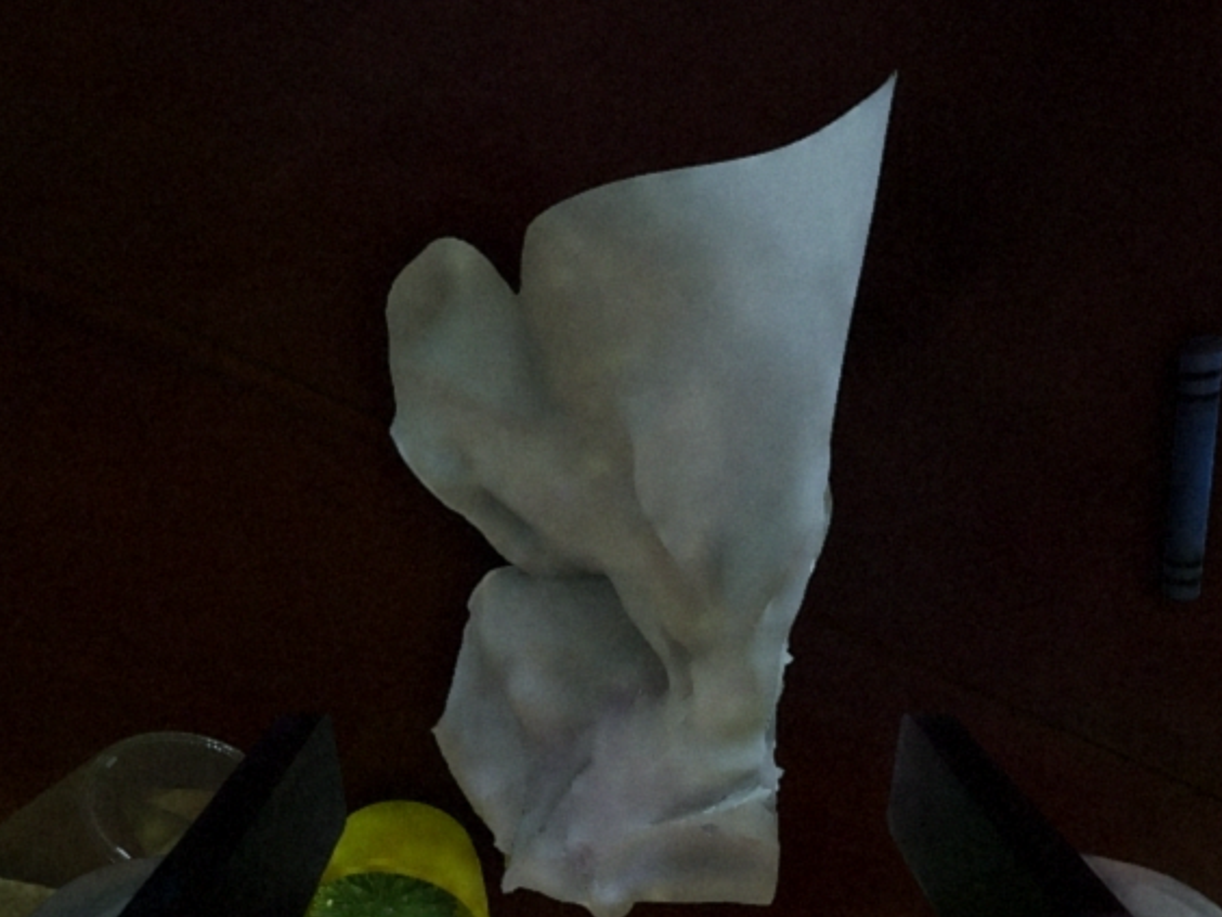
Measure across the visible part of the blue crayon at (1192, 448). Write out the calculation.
Physical size ≈ 7.3 cm
Endpoints: (1177, 600), (1204, 336)
Size in the image = √((1204 − 1177)² + (600 − 336)²) = 265 px
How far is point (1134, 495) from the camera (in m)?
0.183
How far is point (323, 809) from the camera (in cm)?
9.8
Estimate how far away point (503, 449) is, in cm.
14.0
